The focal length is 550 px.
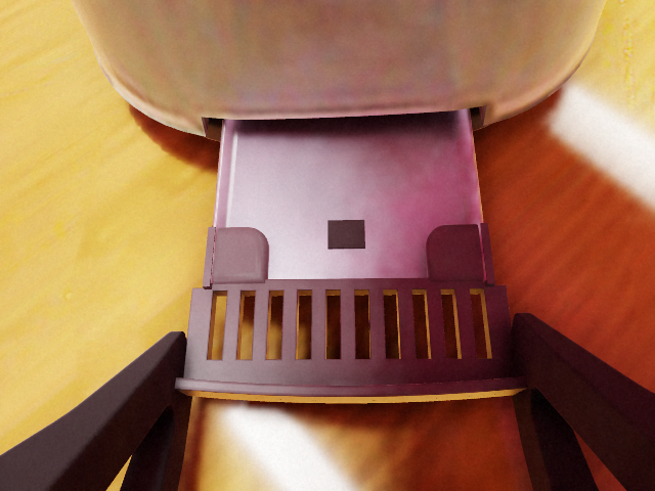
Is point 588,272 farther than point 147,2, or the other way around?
point 588,272

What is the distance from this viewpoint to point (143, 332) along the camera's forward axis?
0.444ft

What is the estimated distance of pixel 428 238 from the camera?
0.120m

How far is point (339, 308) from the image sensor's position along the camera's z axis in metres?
0.136

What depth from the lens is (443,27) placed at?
107 millimetres

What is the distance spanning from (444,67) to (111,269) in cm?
9.6

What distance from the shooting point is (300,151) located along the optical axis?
0.437 feet

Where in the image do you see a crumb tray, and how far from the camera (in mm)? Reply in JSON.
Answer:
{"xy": [387, 190], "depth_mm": 128}

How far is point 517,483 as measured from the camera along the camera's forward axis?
0.388ft

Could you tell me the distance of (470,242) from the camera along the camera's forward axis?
4.66 inches

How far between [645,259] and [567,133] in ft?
0.134

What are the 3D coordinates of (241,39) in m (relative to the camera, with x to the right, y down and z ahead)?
(-0.017, -0.041, 0.109)

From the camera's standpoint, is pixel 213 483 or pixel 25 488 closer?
pixel 25 488

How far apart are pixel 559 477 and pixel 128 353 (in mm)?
98

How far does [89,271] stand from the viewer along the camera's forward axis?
14.3cm

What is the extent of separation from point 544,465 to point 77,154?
14.2 cm

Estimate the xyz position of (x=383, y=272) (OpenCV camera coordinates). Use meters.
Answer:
(0.012, 0.006, 0.120)

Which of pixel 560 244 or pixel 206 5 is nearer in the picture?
pixel 206 5
